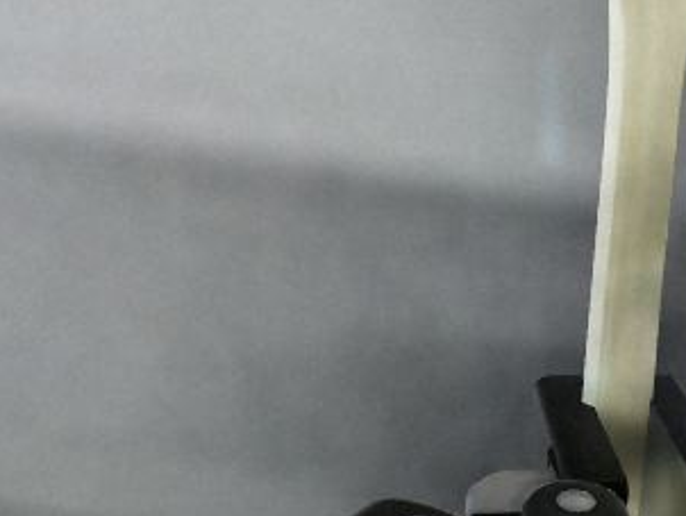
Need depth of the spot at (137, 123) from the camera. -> About 0.23 m from the camera.
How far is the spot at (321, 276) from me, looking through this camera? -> Around 0.23 m.
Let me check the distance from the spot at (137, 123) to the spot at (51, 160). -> approx 0.02 m
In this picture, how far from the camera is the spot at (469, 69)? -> Looks like 0.22 m.
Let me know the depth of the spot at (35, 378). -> Roughly 0.24 m from the viewpoint.
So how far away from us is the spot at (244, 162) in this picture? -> It's 0.23 m away.
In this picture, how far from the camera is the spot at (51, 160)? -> 0.23 m.
